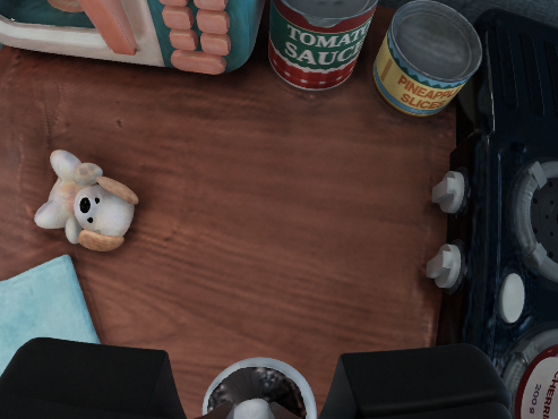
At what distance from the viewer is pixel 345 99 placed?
29.9 centimetres

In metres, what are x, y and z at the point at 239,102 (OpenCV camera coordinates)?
(-0.027, -0.074, 0.294)

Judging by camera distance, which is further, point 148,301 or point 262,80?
point 262,80

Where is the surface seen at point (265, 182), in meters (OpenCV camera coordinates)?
(-0.009, -0.017, 0.281)

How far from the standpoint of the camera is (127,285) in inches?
10.21

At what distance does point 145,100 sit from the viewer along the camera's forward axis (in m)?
0.291

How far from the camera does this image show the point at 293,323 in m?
0.260

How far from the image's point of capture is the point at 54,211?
0.789 feet

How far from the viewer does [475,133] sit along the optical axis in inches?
10.12

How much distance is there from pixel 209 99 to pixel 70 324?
0.585ft

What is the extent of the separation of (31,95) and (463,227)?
322 mm

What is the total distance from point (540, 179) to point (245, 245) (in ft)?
0.632

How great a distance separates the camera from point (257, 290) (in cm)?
26.4

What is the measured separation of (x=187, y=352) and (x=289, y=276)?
7.8 centimetres

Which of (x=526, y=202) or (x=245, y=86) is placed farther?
(x=245, y=86)

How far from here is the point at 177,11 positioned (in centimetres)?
21.9

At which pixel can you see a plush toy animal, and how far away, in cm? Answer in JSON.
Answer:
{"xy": [69, 202], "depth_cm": 24.7}

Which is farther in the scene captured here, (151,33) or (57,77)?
(57,77)

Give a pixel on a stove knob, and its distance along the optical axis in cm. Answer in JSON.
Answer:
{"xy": [453, 195], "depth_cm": 25.7}
